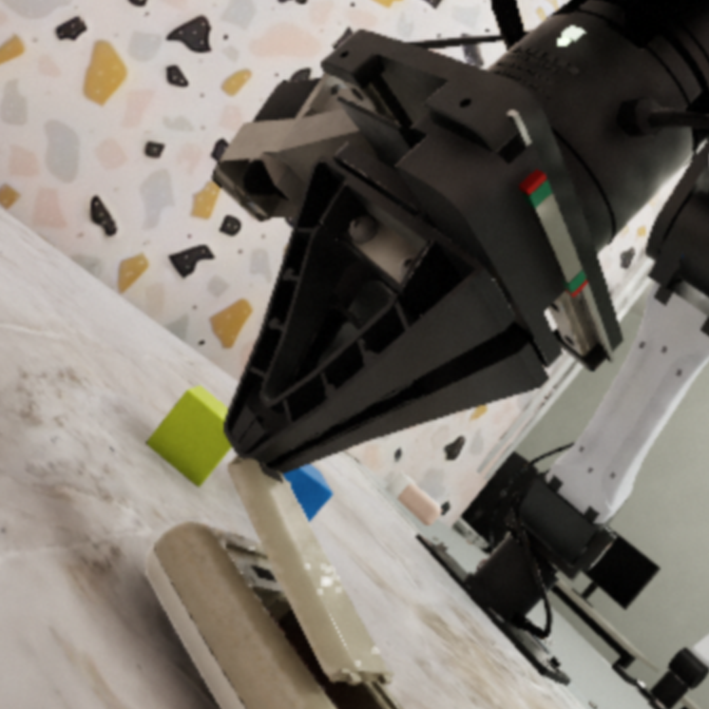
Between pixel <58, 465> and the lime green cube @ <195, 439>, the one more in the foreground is pixel <58, 465>.
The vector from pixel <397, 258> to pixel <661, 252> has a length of 0.301 m.
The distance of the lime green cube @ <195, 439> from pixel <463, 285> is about 0.163 m.
